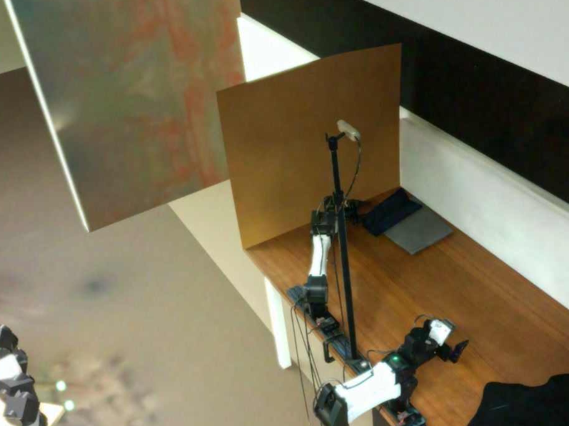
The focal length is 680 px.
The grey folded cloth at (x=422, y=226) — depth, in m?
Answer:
2.92 m
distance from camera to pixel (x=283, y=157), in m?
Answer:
2.81 m
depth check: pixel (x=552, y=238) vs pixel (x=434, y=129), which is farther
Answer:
pixel (x=434, y=129)
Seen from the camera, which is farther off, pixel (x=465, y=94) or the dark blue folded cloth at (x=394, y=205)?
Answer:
the dark blue folded cloth at (x=394, y=205)
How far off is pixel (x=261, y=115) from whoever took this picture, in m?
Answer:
2.65 m
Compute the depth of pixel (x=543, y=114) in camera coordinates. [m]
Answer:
2.26 m
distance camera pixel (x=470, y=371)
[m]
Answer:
2.27 m
